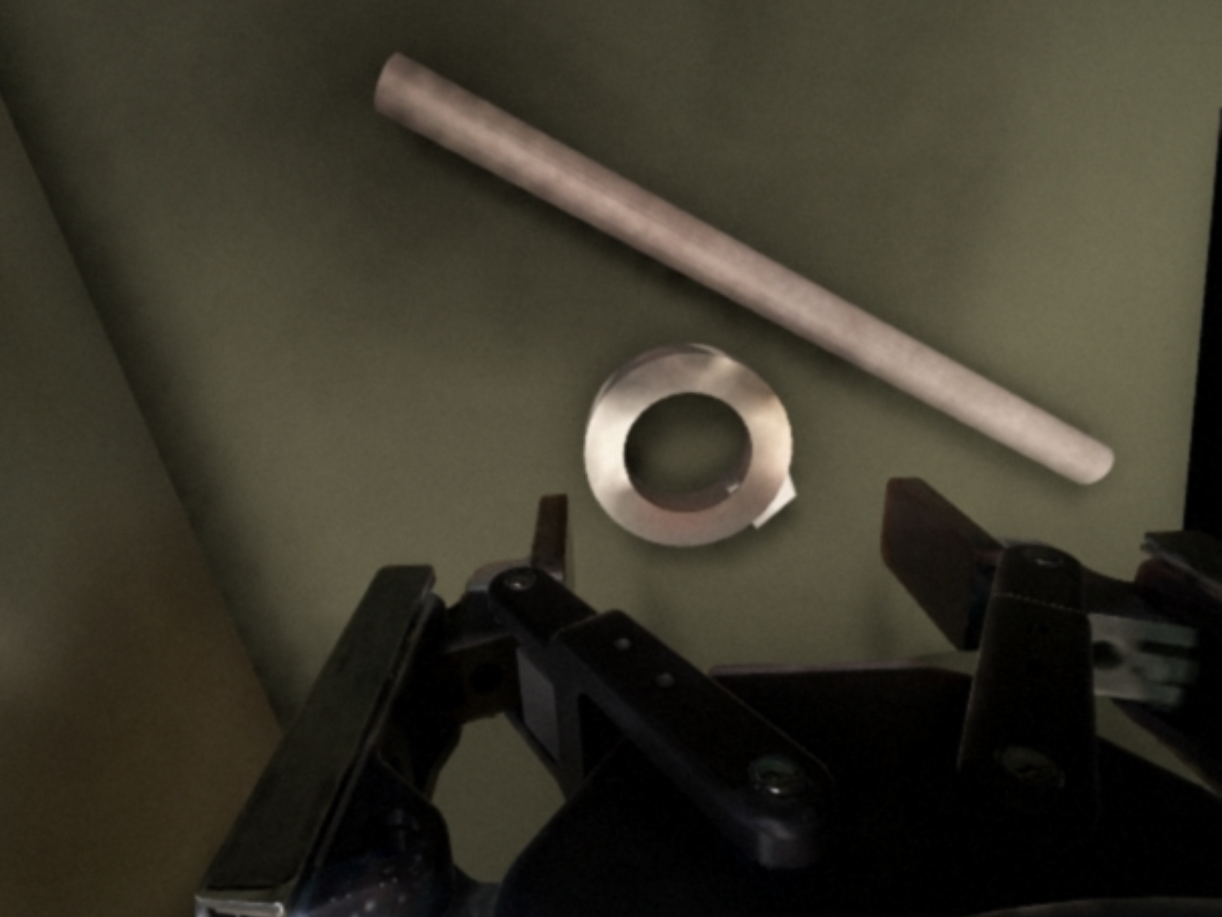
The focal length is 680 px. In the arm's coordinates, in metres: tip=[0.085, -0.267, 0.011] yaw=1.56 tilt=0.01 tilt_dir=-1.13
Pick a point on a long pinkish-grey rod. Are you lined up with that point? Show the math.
Long pinkish-grey rod: pixel (769, 281)
Spot straight below the gripper: (684, 423)
Gap right in the picture ≈ 0.022 m
Gap up in the picture ≈ 0.048 m
Picture right, in the arm's axes = (cos(yaw), sin(yaw)) = (cos(1.56), sin(1.56)) = (0.011, 1.000)
Picture up, in the arm's axes = (-sin(yaw), cos(yaw)) = (-1.000, 0.011)
Move = gap right × picture right + gap up × picture up = 0.022 × (0.011, 1.000) + 0.048 × (-1.000, 0.011) = (-0.048, 0.023) m
Target = tip + move = (0.085, -0.267) + (-0.048, 0.023) = (0.037, -0.244) m
Distance to move = √((-0.048)² + 0.023²) = 0.053 m
Lined up (within 0.02 m)? 0.053 ≥ 0.02, so no
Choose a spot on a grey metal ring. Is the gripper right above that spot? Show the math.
Grey metal ring: pixel (753, 497)
Spot straight below the gripper: (684, 423)
Gap right in the picture ≈ 0.019 m
Gap up in the picture ≈ -0.020 m
Picture right, in the arm's axes = (cos(yaw), sin(yaw)) = (cos(1.56), sin(1.56)) = (0.011, 1.000)
Picture up, in the arm's axes = (-sin(yaw), cos(yaw)) = (-1.000, 0.011)
Move = gap right × picture right + gap up × picture up = 0.019 × (0.011, 1.000) + (-0.020) × (-1.000, 0.011) = (0.020, 0.019) m
Target = tip + move = (0.085, -0.267) + (0.020, 0.019) = (0.105, -0.248) m
Distance to move = √(0.020² + 0.019²) = 0.028 m
Lined up (within 0.02 m)? 0.028 ≥ 0.02, so no
